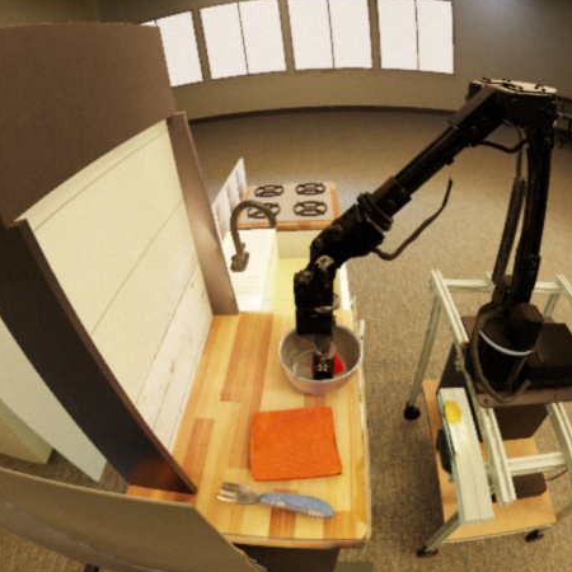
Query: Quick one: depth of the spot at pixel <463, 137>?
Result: approx. 0.309 meters
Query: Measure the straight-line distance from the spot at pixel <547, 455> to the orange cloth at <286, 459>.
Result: approx. 0.372 meters
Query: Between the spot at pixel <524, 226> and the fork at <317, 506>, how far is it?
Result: approx. 0.383 meters
